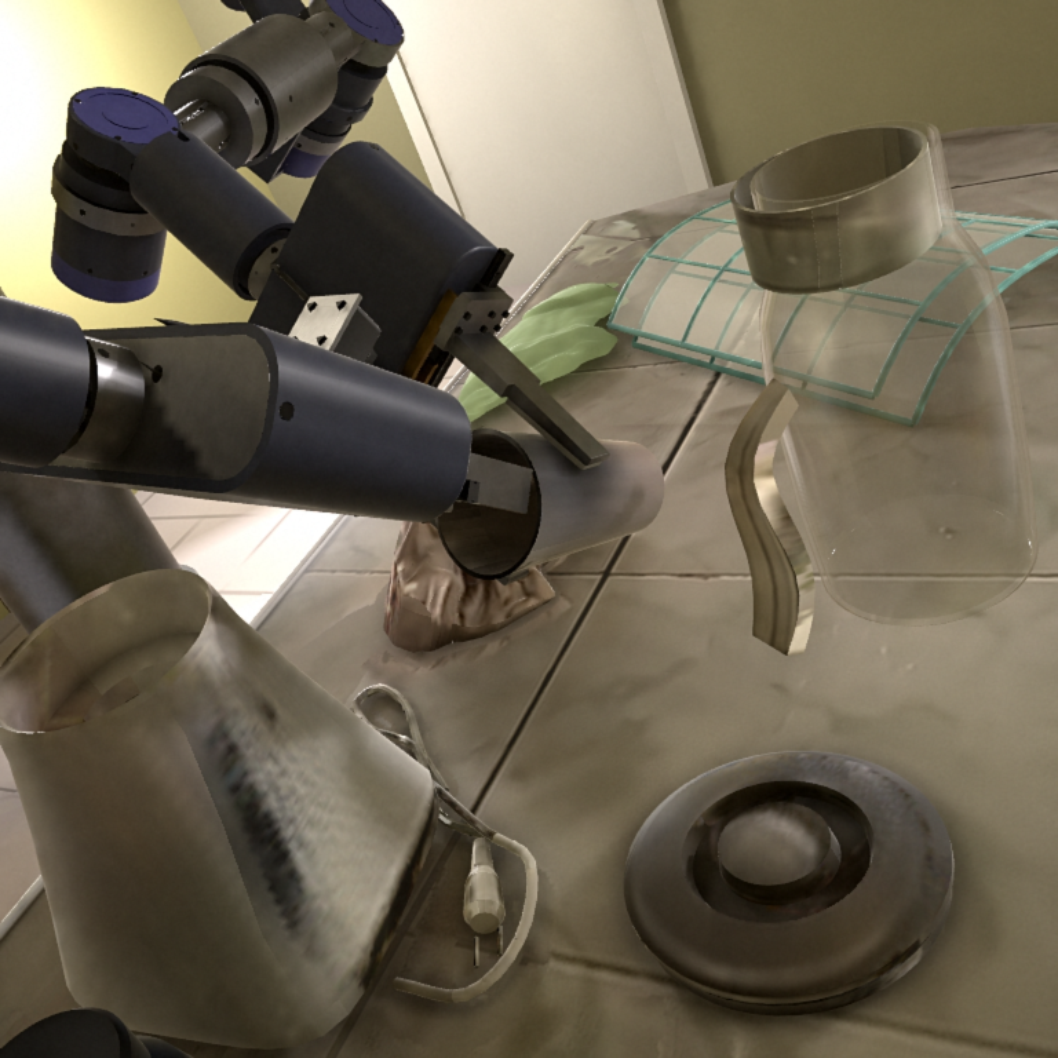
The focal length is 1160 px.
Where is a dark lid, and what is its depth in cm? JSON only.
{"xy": [798, 882], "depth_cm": 46.5}
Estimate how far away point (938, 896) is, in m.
0.447
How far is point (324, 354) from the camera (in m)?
0.331
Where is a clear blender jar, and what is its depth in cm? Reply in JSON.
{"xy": [901, 467], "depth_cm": 52.9}
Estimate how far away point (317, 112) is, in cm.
79.1
